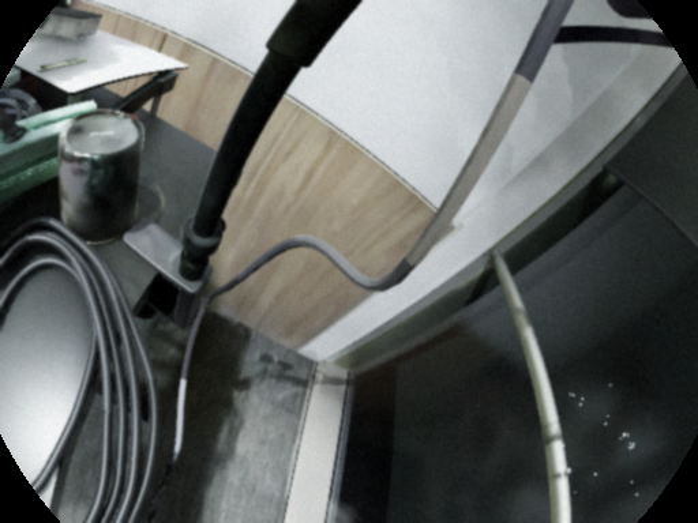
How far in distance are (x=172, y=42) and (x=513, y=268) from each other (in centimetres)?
117.1

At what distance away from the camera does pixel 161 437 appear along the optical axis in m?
0.604

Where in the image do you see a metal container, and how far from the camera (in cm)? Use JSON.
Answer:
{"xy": [96, 170], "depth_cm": 9.1}

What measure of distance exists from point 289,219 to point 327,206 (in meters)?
0.119

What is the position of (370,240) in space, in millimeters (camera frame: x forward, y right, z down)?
(726, 57, -57)

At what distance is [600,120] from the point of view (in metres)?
0.388

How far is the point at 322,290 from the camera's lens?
880 mm

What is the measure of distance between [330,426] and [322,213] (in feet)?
3.036

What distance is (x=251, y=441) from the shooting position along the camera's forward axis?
79.8 centimetres

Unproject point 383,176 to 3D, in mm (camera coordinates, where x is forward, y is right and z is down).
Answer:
(603, 81, -199)

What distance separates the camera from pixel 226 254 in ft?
2.718

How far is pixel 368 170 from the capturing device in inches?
23.57

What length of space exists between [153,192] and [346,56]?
1.532 feet

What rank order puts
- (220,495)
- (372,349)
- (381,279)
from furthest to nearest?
(372,349), (220,495), (381,279)

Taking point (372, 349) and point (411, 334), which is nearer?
point (411, 334)

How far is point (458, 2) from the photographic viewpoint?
0.317 m

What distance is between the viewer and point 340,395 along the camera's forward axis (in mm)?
1166

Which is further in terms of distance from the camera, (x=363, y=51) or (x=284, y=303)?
(x=284, y=303)
